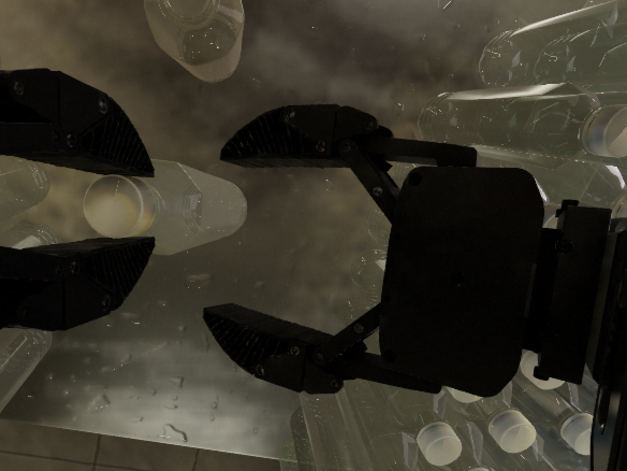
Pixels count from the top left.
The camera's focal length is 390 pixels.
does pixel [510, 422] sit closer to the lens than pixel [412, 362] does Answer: no
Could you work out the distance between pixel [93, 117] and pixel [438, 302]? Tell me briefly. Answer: 0.14 metres or so.
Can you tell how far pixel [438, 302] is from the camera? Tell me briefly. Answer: 0.15 metres, roughly.
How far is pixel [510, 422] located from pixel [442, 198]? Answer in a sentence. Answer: It comes to 0.25 metres.
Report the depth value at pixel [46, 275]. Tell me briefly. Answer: 0.11 metres or so.
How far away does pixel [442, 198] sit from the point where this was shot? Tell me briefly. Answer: Roughly 0.15 metres.
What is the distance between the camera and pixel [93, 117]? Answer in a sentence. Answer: The depth is 0.13 metres.
